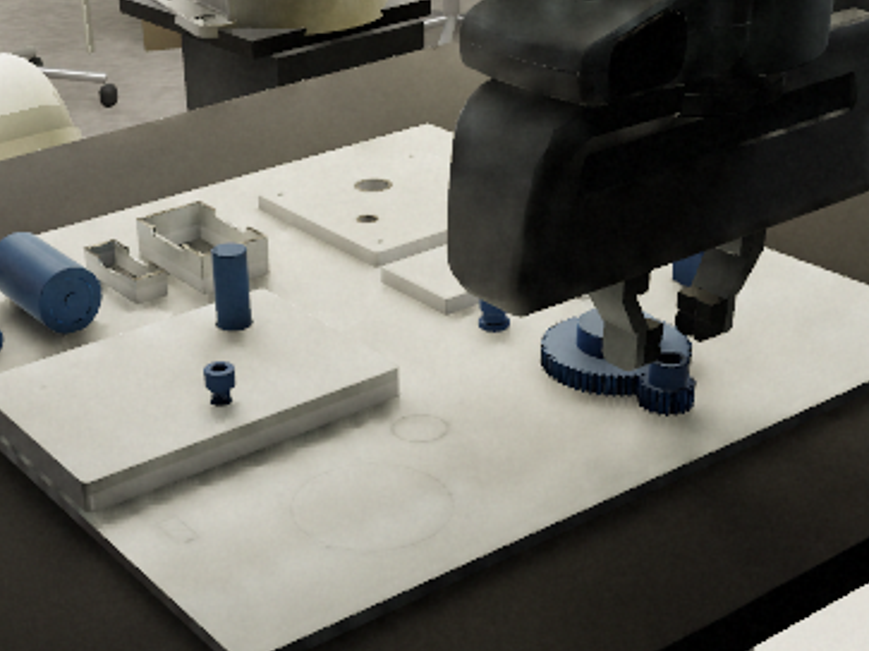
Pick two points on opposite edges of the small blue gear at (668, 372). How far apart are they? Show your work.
Actual size ≈ 2.7 cm
Edge pixels: (663, 413), (671, 349)
Apparent size = √((671 − 663)² + (413 − 349)²) = 64 px
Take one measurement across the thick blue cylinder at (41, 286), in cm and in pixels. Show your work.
Actual size ≈ 3.2 cm
Edge pixels: (26, 310), (64, 254)
Apparent size = √((64 − 26)² + (310 − 254)²) = 68 px
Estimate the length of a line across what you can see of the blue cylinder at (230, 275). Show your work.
Actual size ≈ 3.9 cm
Edge pixels: (228, 241), (234, 330)
Apparent size = √((234 − 228)² + (330 − 241)²) = 89 px
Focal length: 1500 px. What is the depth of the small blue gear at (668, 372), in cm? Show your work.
Distance = focal length × actual size ÷ apparent size = 1500 × 2.7 ÷ 64 = 63.3 cm
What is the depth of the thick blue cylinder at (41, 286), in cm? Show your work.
Distance = focal length × actual size ÷ apparent size = 1500 × 3.2 ÷ 68 = 70.6 cm
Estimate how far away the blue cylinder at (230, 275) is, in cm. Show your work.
Distance = focal length × actual size ÷ apparent size = 1500 × 3.9 ÷ 89 = 65.7 cm
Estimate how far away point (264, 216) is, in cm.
82.0
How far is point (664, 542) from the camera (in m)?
0.54
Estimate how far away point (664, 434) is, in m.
0.59
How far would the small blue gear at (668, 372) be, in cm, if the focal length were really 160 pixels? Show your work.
Distance = focal length × actual size ÷ apparent size = 160 × 2.7 ÷ 64 = 6.8 cm
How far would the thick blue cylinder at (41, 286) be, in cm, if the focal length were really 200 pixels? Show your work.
Distance = focal length × actual size ÷ apparent size = 200 × 3.2 ÷ 68 = 9.4 cm
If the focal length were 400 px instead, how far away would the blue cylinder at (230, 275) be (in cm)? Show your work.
Distance = focal length × actual size ÷ apparent size = 400 × 3.9 ÷ 89 = 17.5 cm
